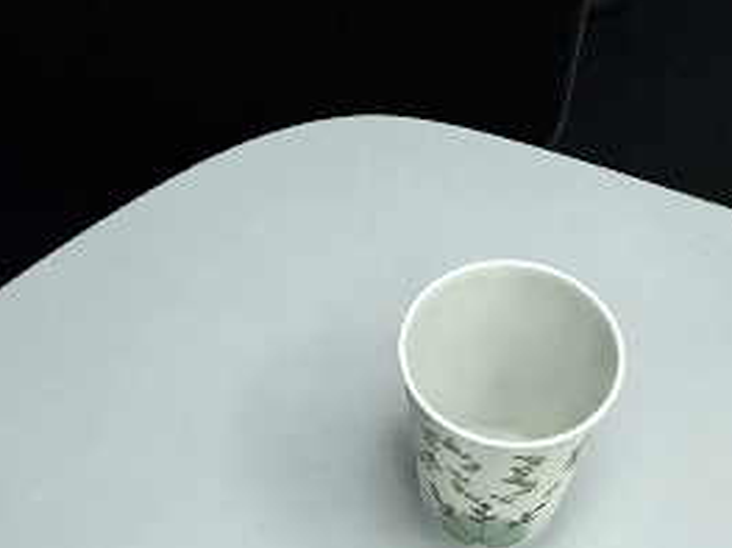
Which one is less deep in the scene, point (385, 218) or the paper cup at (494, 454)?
The paper cup at (494, 454), it seems.
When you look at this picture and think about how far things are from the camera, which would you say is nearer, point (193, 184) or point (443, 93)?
That would be point (193, 184).
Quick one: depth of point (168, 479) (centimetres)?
Around 77.4 cm.
